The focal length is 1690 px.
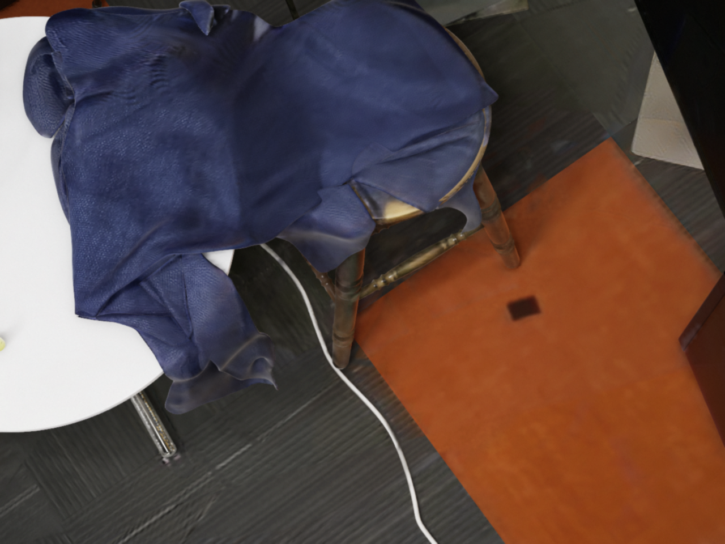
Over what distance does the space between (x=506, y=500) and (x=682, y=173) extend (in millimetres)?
689

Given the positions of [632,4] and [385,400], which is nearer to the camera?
[385,400]

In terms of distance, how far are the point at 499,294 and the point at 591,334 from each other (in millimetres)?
179

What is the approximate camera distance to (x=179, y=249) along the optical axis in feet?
7.457

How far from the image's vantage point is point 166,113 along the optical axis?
7.700ft

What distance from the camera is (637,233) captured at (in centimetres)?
308.2

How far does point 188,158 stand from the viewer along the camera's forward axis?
234.4cm

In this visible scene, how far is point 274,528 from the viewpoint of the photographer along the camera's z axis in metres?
2.954

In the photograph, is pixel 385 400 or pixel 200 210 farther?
pixel 385 400

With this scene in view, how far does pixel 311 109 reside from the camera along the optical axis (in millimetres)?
2502

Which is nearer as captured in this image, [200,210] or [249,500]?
[200,210]

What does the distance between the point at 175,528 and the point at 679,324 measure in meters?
0.968

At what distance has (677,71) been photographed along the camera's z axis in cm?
293.6

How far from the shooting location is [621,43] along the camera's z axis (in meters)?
3.183

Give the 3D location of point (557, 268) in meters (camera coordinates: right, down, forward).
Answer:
(0.354, -0.007, 3.068)

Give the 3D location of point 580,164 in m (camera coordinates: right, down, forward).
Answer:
(0.404, -0.198, 3.120)

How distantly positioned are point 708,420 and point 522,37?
79.9 centimetres
